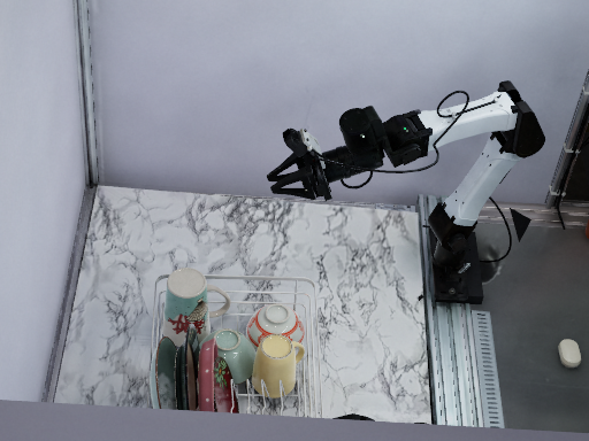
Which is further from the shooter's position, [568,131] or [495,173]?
[568,131]

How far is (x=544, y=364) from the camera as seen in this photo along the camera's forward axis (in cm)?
228.6

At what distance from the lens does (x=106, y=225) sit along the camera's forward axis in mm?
2450

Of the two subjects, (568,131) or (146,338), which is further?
(568,131)

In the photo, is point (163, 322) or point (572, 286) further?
point (572, 286)

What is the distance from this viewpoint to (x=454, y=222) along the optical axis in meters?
2.284

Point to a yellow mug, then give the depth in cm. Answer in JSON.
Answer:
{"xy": [281, 354], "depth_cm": 208.7}

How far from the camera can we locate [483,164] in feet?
7.296

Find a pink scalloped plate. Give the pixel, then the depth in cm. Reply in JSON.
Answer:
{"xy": [204, 386], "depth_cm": 195.9}

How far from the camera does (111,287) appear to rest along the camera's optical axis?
233.3 cm

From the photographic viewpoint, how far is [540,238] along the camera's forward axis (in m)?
2.524

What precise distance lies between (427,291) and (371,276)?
121 millimetres

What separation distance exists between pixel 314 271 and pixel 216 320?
0.243m

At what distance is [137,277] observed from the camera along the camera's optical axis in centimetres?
235.7

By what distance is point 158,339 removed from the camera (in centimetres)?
225.2

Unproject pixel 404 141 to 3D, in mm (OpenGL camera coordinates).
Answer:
(195, 140, -2048)

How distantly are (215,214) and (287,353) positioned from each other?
1.660 ft

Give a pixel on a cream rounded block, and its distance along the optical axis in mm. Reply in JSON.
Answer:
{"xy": [568, 348], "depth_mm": 2286}

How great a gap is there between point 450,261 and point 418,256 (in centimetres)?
9.7

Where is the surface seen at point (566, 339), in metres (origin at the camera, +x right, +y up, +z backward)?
(0.544, -0.238, -2.306)
